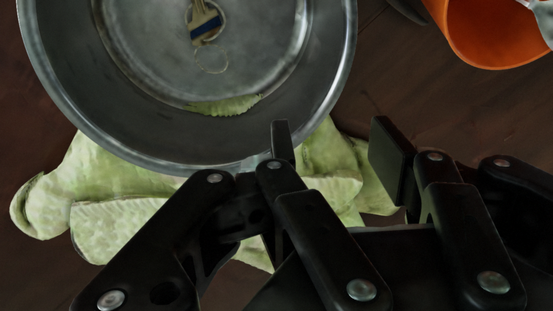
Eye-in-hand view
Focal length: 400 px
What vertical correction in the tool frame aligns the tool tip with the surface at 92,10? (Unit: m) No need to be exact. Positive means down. -0.04
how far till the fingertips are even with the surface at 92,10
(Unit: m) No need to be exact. 0.10
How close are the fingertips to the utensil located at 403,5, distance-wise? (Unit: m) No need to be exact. 0.13
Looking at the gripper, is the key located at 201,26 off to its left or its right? left
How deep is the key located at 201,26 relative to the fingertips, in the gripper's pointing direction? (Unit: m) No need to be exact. 0.11
